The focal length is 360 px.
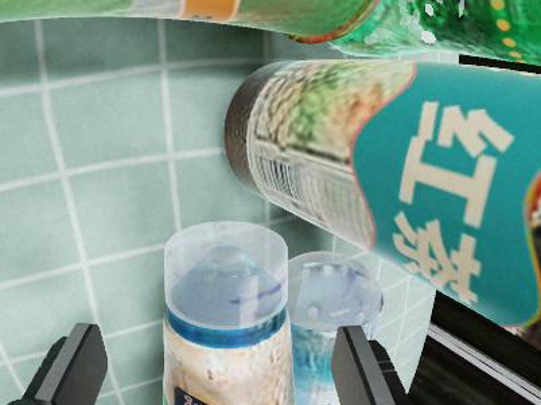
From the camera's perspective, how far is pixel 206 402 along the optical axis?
12.5 cm

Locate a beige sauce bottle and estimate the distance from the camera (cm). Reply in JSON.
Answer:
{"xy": [213, 341], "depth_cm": 11.2}

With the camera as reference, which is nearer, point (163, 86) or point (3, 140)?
point (3, 140)

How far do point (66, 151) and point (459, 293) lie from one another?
0.13 metres

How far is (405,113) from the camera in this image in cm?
7.6

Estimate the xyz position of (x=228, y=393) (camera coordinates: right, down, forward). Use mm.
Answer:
(-15, 71, 119)

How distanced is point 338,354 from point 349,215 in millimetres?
49

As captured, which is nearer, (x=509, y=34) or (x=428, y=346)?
(x=509, y=34)

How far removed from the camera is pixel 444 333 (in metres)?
0.65

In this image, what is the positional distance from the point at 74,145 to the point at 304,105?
81 millimetres

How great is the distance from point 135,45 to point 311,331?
0.439 feet

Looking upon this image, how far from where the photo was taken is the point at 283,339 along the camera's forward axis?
12.9 cm

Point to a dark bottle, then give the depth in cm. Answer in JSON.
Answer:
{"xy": [400, 172], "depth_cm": 7.5}

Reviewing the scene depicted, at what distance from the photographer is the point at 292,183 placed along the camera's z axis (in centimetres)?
11.1

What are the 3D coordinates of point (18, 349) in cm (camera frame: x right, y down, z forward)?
(-10.8, 6.3, 11.7)

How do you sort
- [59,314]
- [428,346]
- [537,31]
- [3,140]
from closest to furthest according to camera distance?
[537,31], [3,140], [59,314], [428,346]

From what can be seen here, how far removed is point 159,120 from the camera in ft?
0.43

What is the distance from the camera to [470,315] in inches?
23.54

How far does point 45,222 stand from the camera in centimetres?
11.4
